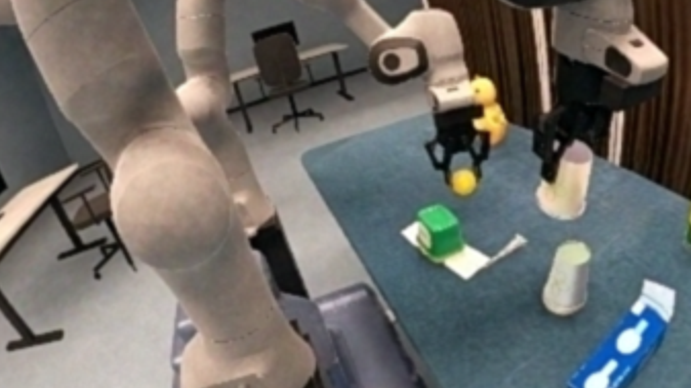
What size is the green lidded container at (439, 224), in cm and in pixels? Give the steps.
Actual span: about 9.8 cm
Edges: (429, 207), (446, 256)
Span in the image = sqrt((446 - 429)^2 + (256 - 207)^2) = 52 px
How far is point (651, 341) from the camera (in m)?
0.307
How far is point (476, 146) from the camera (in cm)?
102.4
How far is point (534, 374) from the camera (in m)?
0.393
